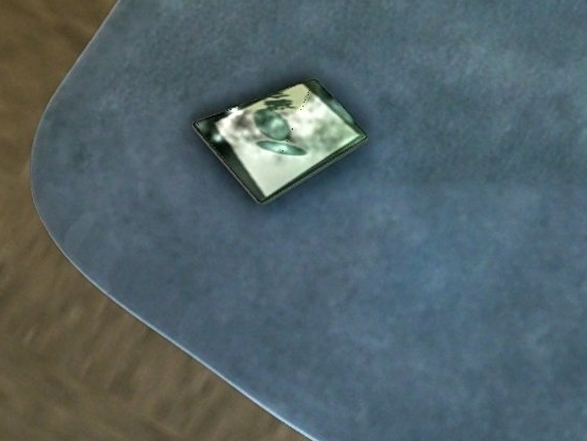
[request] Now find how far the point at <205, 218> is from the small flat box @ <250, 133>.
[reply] roughly 37 mm
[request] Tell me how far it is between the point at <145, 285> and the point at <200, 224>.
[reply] roughly 31 mm
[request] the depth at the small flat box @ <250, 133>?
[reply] roughly 1006 mm
